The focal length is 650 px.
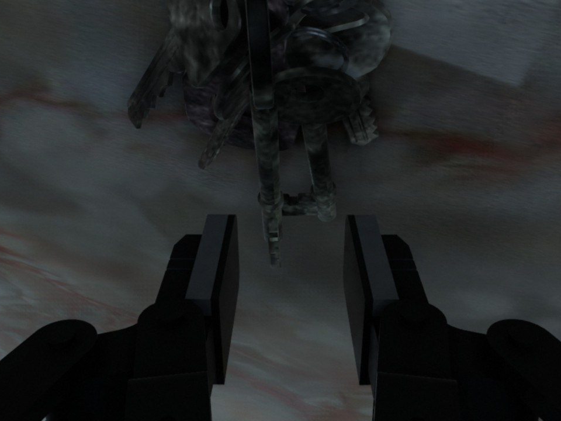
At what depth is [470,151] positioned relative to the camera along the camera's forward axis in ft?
0.547

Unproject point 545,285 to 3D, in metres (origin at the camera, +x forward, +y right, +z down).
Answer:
(0.223, 0.091, 0.026)

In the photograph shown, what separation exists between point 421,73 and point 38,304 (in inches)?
12.51

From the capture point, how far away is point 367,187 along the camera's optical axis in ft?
0.635

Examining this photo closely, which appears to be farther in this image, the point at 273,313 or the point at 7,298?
the point at 7,298

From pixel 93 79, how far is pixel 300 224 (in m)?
0.084

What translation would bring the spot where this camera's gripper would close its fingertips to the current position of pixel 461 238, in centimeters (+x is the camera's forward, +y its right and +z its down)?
(4.9, 5.5, -0.3)

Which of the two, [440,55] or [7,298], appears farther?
[7,298]

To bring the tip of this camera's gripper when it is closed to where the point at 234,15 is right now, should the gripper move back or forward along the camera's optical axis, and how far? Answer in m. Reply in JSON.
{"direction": "back", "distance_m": 0.038}

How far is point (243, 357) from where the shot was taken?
39.7 cm

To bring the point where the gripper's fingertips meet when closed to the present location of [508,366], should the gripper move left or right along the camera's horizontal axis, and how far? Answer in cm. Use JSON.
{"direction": "right", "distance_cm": 3.6}

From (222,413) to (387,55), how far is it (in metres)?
0.492

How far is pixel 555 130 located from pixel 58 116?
14.0 cm

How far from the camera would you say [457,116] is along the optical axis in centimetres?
15.6

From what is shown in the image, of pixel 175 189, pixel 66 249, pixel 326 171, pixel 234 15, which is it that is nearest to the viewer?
pixel 234 15

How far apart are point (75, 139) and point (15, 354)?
4.29 inches

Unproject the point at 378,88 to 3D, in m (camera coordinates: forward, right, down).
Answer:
(0.154, 0.023, -0.029)

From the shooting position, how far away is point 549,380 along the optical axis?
0.345 ft

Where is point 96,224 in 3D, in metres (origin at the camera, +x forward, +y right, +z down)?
(0.264, -0.074, 0.006)

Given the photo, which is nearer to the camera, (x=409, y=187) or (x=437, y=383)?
(x=437, y=383)

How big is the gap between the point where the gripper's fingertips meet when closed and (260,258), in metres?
0.100

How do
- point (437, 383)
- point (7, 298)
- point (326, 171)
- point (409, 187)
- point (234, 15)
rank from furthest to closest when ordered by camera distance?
point (7, 298)
point (409, 187)
point (326, 171)
point (234, 15)
point (437, 383)

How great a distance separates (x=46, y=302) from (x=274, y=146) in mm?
280

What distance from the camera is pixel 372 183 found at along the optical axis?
0.191 m

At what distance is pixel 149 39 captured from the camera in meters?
0.158

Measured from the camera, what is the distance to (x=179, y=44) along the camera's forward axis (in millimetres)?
140

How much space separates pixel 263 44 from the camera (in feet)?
0.370
